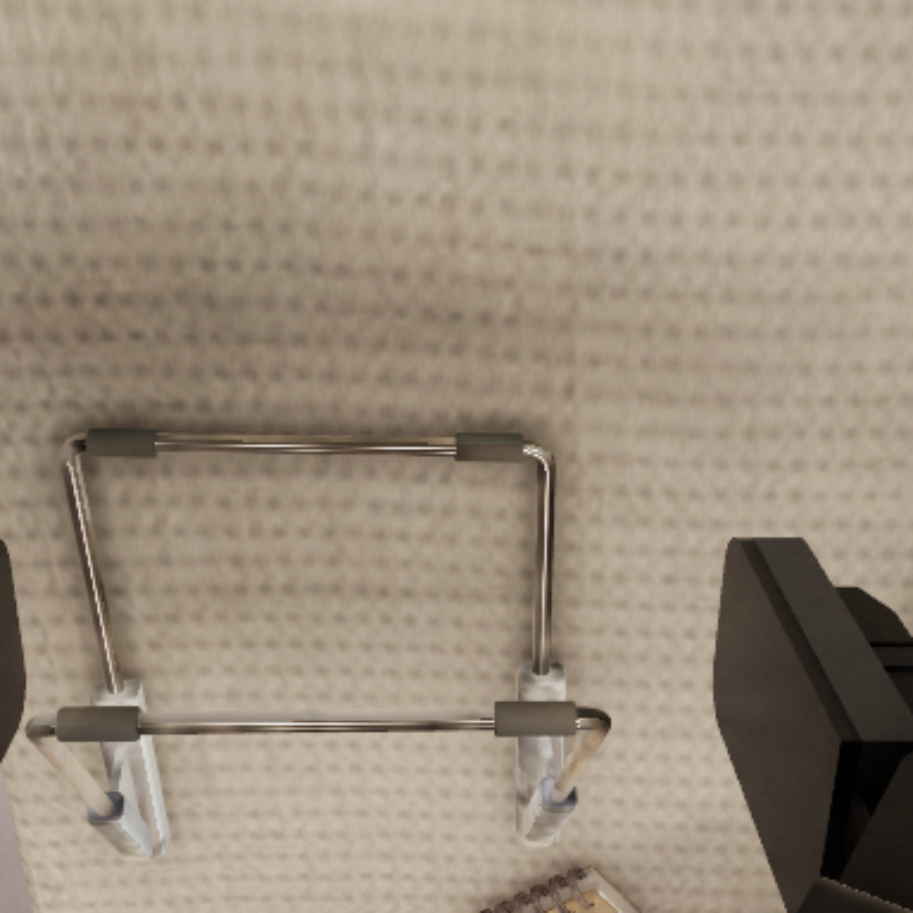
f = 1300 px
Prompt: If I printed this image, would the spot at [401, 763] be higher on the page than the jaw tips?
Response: No.

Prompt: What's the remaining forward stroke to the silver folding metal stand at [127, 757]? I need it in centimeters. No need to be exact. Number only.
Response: 25

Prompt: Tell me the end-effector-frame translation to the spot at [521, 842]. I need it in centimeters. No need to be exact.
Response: right 4, down 24, forward 25

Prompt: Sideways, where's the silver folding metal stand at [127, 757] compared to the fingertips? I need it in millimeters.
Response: left 94

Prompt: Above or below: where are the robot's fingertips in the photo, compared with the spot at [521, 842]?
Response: Above.

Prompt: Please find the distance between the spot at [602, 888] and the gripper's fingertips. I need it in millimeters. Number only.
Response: 384

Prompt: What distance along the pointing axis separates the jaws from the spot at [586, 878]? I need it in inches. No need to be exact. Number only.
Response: 10

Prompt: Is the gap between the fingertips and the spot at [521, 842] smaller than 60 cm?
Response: Yes.

